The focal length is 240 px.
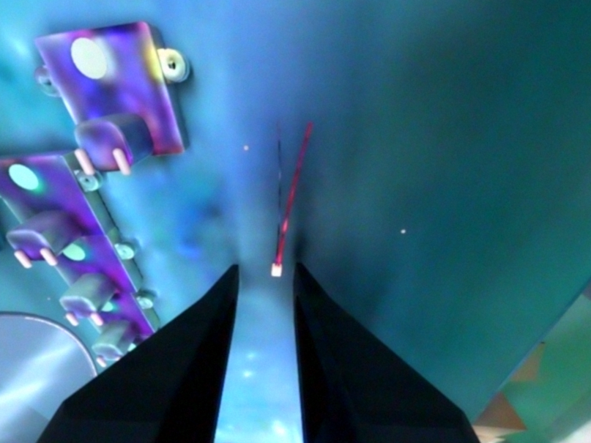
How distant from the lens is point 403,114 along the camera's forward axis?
0.09 meters

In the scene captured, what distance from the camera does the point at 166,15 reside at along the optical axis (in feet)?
0.22

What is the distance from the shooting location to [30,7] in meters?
0.06

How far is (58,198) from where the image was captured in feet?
0.28

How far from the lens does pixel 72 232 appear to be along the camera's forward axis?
0.09 m

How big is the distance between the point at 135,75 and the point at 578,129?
0.15m

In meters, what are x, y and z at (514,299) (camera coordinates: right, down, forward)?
(0.114, 0.041, 0.142)

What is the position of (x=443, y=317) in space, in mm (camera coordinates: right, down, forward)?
(82, 54, 148)

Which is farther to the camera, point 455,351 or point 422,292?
point 455,351

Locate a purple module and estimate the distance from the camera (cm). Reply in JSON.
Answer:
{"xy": [140, 114], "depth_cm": 7.3}

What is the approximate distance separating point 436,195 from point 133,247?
0.14 m

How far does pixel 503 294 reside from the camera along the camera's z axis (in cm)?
14.0

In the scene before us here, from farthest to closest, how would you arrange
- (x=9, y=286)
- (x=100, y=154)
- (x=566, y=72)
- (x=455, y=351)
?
(x=455, y=351) > (x=9, y=286) > (x=566, y=72) > (x=100, y=154)

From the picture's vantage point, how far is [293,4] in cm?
6.9

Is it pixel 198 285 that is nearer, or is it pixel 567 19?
pixel 567 19

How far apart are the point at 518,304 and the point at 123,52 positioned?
0.21 meters

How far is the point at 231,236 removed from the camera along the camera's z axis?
0.11m
